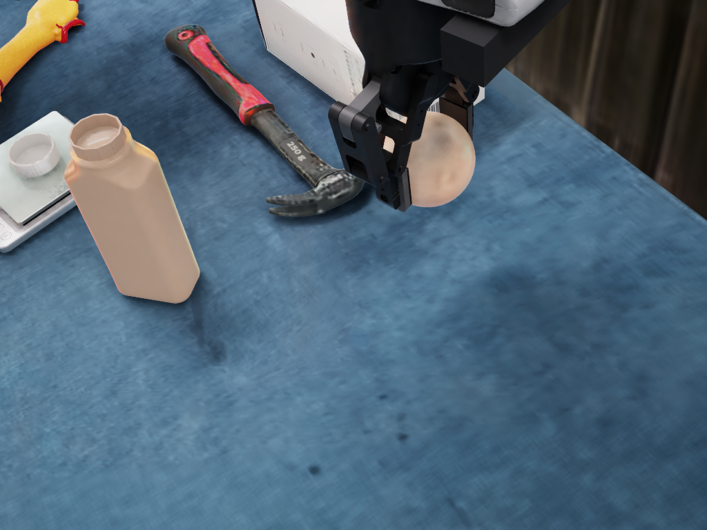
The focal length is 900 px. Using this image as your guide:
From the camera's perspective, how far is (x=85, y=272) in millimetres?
723

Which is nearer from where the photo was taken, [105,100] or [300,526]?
[300,526]

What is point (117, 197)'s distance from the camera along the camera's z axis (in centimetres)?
60.3

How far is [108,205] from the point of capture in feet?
2.01

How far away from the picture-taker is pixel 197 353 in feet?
2.17

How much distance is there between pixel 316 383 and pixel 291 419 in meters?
0.03

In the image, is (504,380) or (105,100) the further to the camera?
(105,100)

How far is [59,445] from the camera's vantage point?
2.060 ft

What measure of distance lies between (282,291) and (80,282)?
0.17 m

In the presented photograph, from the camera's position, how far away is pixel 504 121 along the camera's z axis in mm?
775

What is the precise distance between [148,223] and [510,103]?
0.34 m

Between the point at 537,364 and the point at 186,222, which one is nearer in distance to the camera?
the point at 537,364

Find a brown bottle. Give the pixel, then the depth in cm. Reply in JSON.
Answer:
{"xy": [130, 212], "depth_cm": 61.2}

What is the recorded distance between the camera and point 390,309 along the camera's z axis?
66.7 cm

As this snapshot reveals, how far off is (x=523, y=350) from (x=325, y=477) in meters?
0.16

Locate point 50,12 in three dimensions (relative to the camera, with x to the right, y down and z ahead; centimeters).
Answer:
(-30.6, -25.6, 91.3)

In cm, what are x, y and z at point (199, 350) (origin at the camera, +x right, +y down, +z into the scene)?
(-11.3, 6.3, 66.4)

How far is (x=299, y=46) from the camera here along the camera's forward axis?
0.81m
